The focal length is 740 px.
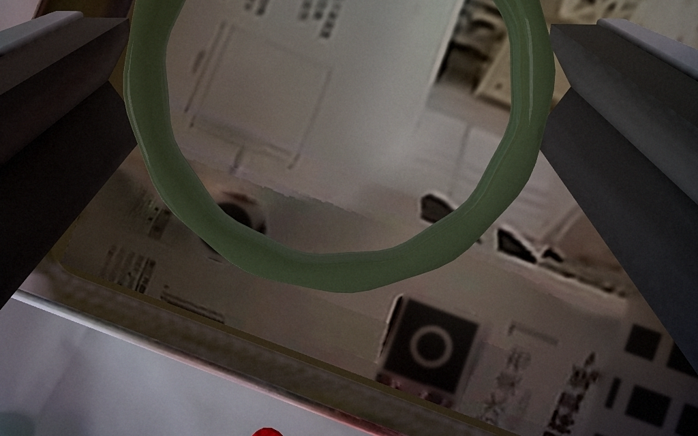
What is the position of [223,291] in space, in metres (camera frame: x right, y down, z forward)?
(-0.034, 0.020, 0.200)

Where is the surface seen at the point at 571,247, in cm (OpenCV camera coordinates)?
(6.0, 0.8, 19.9)

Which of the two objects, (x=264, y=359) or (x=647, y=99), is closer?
(x=647, y=99)

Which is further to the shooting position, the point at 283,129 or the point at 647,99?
the point at 283,129

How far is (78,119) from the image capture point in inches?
4.17

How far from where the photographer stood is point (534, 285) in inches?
7.82

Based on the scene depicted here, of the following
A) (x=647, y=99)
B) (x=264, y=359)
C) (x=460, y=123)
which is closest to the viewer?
(x=647, y=99)

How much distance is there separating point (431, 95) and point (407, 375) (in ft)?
0.25

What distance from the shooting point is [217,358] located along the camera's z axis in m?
0.16

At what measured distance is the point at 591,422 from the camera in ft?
0.65

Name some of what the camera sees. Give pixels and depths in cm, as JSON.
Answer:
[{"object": "green bangle", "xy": [328, 272], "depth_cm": 12.1}]

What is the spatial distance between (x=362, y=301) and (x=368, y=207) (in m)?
0.03

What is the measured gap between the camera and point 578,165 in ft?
0.34

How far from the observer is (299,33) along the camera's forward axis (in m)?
0.20

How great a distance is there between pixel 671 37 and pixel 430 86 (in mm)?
67

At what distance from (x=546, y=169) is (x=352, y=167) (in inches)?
2.07

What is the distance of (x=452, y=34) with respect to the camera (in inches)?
7.99

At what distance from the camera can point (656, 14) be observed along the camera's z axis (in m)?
0.20
